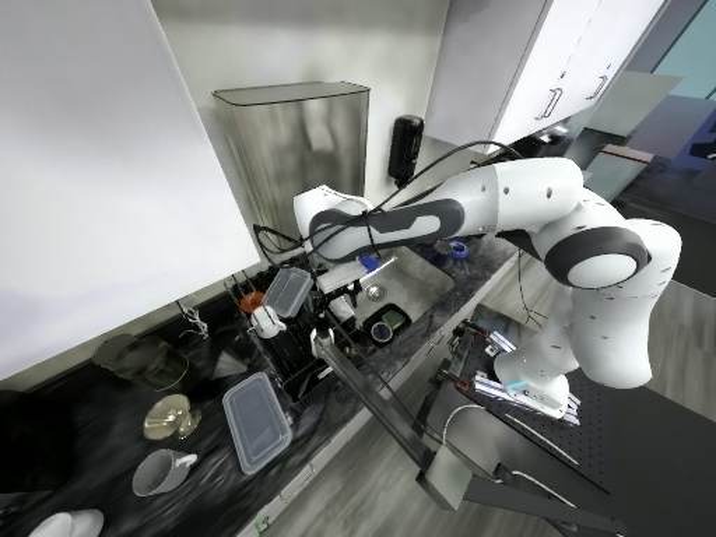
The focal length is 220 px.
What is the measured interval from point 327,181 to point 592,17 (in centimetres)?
118.6

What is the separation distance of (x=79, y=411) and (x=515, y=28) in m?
1.754

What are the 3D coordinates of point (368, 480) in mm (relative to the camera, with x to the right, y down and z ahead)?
(58, 1164, 1196)

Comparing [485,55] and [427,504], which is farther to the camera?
[427,504]

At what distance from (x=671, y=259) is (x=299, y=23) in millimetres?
870

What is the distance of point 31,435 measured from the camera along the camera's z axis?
52.6cm

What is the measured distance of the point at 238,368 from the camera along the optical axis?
27.22 inches

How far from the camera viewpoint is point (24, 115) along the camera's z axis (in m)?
0.191

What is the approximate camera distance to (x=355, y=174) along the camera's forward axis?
0.656 metres

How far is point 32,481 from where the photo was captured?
48.4 centimetres

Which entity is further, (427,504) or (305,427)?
(427,504)

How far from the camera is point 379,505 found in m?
1.133

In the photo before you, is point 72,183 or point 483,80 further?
point 483,80

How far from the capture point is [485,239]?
1247 mm

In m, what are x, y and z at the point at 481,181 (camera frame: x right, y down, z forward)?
(0.187, -0.132, 0.328)

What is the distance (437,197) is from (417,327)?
2.103 ft

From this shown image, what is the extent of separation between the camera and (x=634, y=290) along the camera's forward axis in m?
0.363
